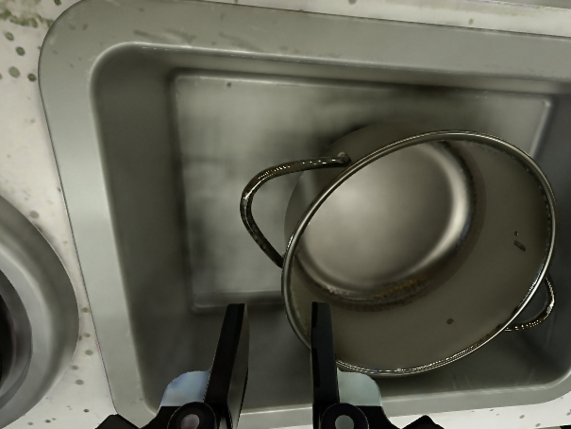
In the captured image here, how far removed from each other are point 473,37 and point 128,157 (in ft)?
0.412

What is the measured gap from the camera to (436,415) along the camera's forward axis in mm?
197

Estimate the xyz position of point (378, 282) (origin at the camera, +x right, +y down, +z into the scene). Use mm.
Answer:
(62, 45, 235)

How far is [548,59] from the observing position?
0.393ft

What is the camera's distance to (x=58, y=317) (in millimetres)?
135

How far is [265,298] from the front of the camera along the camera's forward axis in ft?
0.763

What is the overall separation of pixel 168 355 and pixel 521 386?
0.196 meters

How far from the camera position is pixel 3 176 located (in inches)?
4.78

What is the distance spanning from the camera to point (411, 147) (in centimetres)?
19.9

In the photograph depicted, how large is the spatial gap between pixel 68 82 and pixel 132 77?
0.029m

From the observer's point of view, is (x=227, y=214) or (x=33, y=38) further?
(x=227, y=214)

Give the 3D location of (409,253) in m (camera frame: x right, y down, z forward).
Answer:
(0.080, 0.026, 0.229)

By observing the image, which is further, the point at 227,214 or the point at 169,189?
the point at 227,214

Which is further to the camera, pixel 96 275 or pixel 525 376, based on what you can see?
pixel 525 376

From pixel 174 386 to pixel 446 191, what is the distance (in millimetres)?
181

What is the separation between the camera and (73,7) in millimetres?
103

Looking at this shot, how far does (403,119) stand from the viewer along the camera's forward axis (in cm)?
19.3
